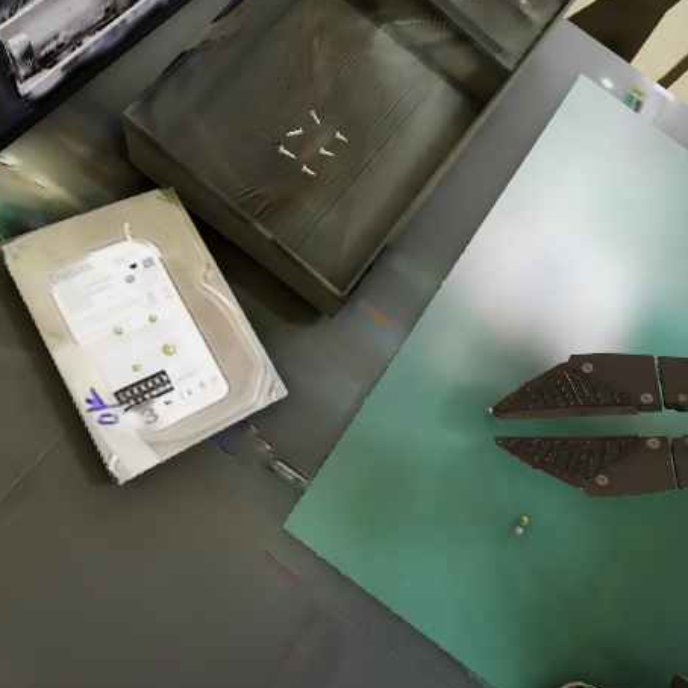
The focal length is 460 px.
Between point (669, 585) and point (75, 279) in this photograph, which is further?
point (669, 585)

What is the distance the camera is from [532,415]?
0.912 ft

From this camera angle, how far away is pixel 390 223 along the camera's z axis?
1.048 feet

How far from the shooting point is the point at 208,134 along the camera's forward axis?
292mm

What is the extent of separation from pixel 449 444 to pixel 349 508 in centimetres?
7.6

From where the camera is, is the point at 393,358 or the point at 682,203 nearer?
the point at 393,358

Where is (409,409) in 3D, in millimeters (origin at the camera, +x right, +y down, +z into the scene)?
(37, 42, 295)

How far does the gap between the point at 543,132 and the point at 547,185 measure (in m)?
0.048

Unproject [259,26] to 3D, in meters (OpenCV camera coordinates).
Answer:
(-0.060, -0.212, 0.312)

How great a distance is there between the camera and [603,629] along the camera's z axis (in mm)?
298

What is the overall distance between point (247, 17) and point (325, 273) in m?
0.167

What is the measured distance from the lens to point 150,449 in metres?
0.217

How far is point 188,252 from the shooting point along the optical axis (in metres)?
0.251

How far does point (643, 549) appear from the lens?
1.059ft

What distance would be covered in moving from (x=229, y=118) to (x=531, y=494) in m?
0.307

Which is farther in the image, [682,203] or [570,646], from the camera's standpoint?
[682,203]

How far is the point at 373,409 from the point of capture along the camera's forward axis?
28.7cm
